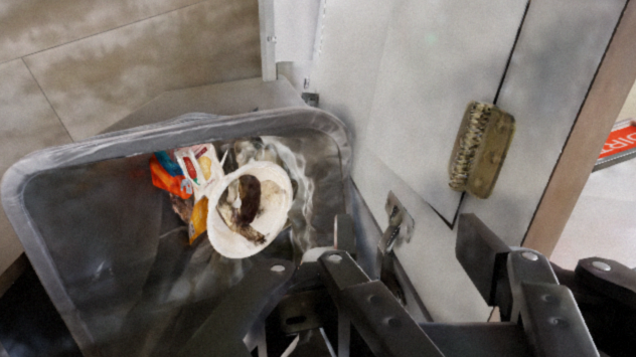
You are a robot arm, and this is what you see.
What's the depth to the sachet located at (211, 173)? I need it in centimetres. Format: JSON -> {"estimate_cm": 57.7}
Determine whether the white bowl located at (269, 217) is positioned at a distance of less than 100cm from the camera. Format: JSON -> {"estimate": true}
What depth would a depth sensor at the camera report for the brown food waste located at (235, 198)? I need it in centimetres. Format: JSON -> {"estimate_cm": 54.6}
What's the depth to the point at (284, 85)? I need it in centimetres. Format: JSON -> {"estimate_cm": 73.0}
depth from camera for the point at (607, 20)
I need it in centimetres. Format: JSON -> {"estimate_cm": 14.4}
